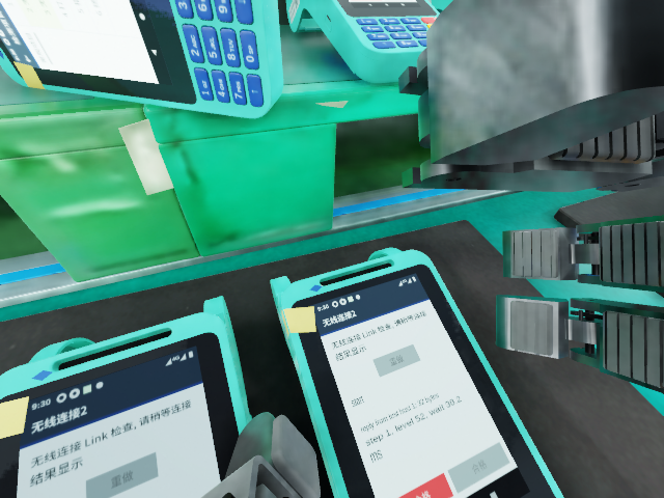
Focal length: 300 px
Relative to the camera, point (92, 489) sits at a depth of 0.088m.
Measured from the camera, point (245, 243) is 0.230m away.
By my estimate, point (416, 81) is 0.063m from the camera.
The distance between the lens and point (433, 418) is 0.111m.
The distance between the lens and point (473, 394) is 0.117m.
Point (395, 178) is more remote from the camera than point (204, 451) by 0.229m.
